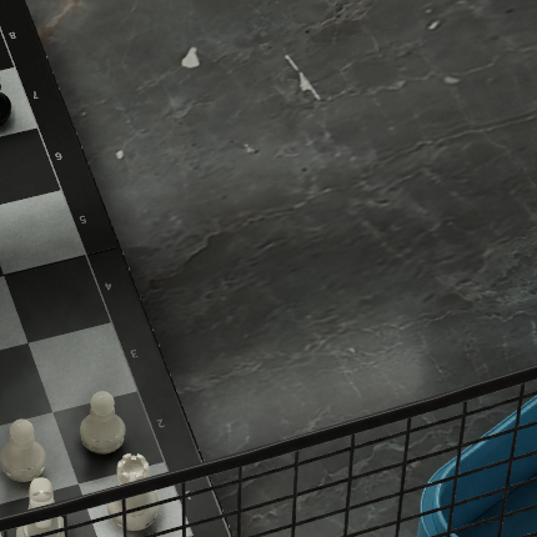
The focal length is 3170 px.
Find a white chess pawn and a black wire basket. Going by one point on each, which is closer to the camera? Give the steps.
White chess pawn: pixel (23, 453), depth ≈ 110.6 cm
Black wire basket: pixel (190, 473), depth ≈ 66.9 cm
Compare the depths: 66.9 < 110.6
Answer: black wire basket
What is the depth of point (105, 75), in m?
1.250
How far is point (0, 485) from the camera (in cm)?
111.2
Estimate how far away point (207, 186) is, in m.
1.215
